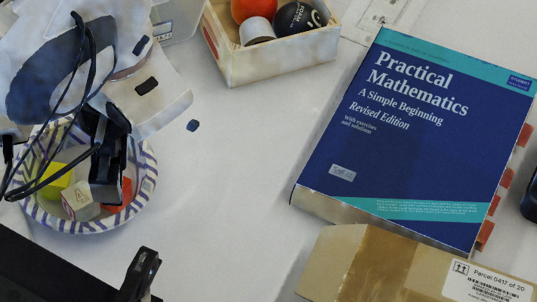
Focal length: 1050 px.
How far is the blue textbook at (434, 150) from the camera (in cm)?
105.6
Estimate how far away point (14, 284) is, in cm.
88.3
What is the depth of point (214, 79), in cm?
121.8
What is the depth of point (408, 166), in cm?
107.8
